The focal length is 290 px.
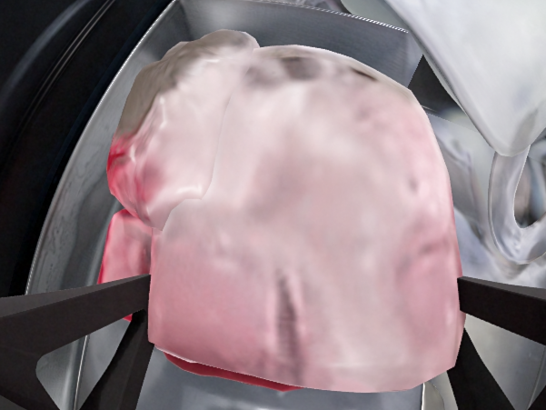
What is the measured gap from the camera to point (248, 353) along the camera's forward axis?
0.08m

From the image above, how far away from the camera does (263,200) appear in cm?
8.6

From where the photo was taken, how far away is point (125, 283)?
0.241 feet

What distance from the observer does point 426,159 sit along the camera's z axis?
0.09 metres

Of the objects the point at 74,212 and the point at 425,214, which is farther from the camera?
the point at 74,212

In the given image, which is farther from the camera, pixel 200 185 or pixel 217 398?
pixel 217 398

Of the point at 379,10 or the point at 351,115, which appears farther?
the point at 379,10

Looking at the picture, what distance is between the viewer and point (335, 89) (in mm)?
93

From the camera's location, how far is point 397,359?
0.07 m

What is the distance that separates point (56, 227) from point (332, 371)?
138mm

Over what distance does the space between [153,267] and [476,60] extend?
0.554 feet

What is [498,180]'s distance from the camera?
13.2 centimetres

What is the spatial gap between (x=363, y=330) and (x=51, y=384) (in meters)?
0.18

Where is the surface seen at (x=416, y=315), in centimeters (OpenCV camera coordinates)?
(3.8, 3.0, 6.9)

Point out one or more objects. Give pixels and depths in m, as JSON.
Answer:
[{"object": "pink packaged meat", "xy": [284, 290], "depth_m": 0.079}]

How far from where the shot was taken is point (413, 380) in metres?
0.07

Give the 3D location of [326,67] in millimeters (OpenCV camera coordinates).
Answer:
(18, -48, 94)

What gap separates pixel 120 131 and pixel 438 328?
0.379 feet
